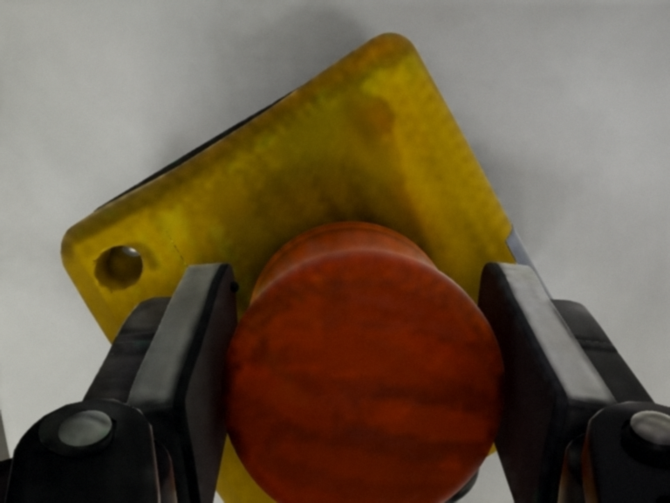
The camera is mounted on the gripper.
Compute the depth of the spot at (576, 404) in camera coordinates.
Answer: Approximately 0.074 m.
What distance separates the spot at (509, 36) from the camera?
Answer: Approximately 0.188 m.
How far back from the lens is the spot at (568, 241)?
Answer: Approximately 0.197 m.
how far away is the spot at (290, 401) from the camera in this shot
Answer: Approximately 0.087 m.
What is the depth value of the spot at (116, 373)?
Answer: Approximately 0.086 m.
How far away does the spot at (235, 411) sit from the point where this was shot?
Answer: Approximately 0.089 m.
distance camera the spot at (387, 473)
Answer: Approximately 0.088 m.
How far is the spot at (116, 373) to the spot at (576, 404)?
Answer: Approximately 0.053 m.
